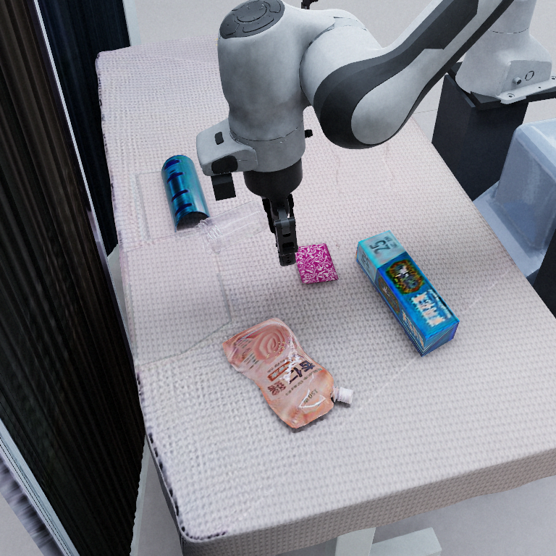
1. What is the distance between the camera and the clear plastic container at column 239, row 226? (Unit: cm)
111.9
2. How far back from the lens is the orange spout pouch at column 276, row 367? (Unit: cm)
96.0
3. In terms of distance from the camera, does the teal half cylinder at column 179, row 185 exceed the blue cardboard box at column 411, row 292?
Yes
